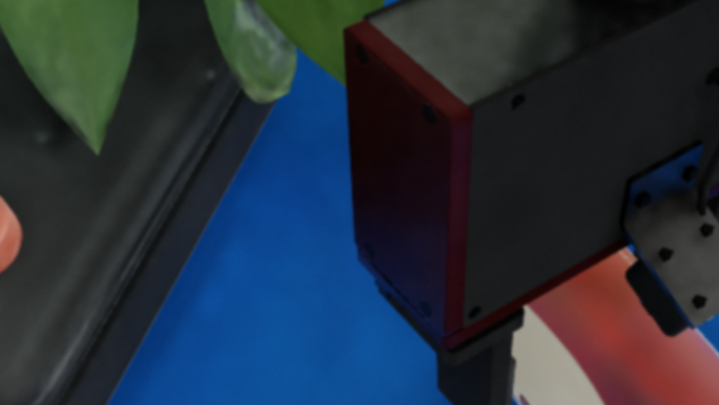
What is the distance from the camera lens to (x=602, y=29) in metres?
0.28

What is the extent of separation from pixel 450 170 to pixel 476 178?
0.01 metres

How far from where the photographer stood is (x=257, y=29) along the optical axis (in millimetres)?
415

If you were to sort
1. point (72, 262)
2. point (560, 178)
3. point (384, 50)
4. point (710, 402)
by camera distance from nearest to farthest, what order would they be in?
point (384, 50)
point (560, 178)
point (710, 402)
point (72, 262)

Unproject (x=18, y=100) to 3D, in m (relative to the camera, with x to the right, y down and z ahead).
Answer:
(-0.126, -0.038, 0.443)

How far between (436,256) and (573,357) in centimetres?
9.7

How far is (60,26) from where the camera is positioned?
15.72 inches

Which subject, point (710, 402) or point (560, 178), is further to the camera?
point (710, 402)

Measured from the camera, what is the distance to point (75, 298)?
401mm

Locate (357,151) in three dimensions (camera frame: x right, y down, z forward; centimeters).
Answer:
(-0.1, -1.3, 31.2)

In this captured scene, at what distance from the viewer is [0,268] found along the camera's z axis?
0.40 m

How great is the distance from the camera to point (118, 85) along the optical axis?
40.7 centimetres

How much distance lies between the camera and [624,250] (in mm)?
401

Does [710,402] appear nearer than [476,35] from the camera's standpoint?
No

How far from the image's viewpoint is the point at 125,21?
406 mm

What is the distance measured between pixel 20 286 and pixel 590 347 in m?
0.19

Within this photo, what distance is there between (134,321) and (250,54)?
111mm

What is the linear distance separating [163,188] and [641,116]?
191 millimetres

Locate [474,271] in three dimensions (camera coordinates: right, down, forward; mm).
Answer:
(30, 18, 304)

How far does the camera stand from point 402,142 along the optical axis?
11.28 inches

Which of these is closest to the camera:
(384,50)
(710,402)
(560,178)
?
(384,50)

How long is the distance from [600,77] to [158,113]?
196mm

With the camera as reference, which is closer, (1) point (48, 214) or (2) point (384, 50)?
(2) point (384, 50)
